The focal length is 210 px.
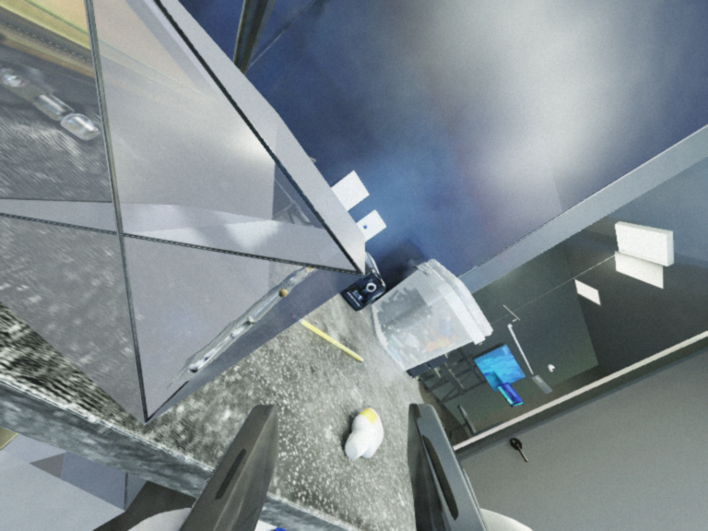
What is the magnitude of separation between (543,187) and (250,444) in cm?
97.1

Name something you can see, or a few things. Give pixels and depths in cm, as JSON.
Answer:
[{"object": "white bottle", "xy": [369, 418], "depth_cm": 26.5}]

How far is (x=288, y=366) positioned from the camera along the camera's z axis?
0.772ft

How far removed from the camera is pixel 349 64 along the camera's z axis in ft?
1.765

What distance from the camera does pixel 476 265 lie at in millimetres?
810

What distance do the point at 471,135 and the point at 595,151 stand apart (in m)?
0.420

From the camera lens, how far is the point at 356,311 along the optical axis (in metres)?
0.539

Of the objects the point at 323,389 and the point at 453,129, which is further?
the point at 453,129

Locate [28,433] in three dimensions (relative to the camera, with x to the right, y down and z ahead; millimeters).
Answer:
(-162, 83, 106)

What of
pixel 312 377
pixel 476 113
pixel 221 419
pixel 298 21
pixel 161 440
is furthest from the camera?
pixel 476 113

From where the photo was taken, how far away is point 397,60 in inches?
21.34

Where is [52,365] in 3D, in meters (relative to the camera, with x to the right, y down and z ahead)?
(-0.147, 0.049, 0.104)

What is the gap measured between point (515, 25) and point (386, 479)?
3.201 feet

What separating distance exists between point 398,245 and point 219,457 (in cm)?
69.0

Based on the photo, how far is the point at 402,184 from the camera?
0.668 meters

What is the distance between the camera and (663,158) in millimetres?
695

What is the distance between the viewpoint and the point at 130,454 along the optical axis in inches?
4.65

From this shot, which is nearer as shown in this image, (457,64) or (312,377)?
(312,377)
